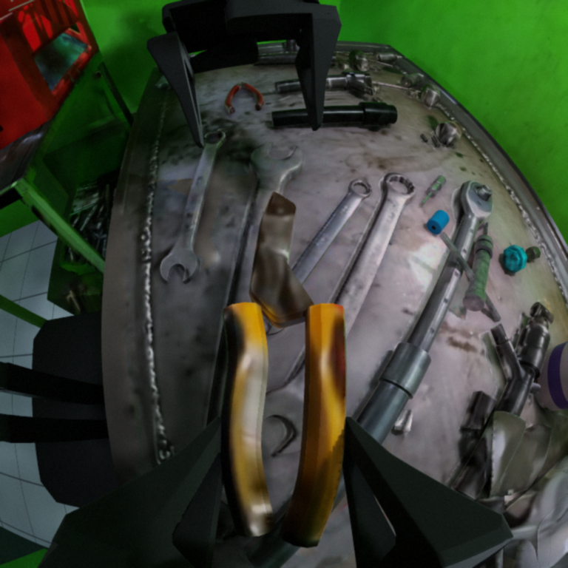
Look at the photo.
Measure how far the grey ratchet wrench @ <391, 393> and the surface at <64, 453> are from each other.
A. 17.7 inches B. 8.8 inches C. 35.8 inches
C
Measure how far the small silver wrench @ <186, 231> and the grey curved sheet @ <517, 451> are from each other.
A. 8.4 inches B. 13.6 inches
B
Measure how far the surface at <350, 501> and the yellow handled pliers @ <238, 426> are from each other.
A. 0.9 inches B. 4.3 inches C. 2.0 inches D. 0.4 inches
C
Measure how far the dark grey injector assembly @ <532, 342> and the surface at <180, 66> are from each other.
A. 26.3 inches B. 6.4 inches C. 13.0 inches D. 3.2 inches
C
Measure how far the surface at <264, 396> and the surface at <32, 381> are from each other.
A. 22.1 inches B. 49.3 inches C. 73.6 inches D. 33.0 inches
A
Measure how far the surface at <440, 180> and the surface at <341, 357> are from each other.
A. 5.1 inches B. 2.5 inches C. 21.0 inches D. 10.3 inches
D
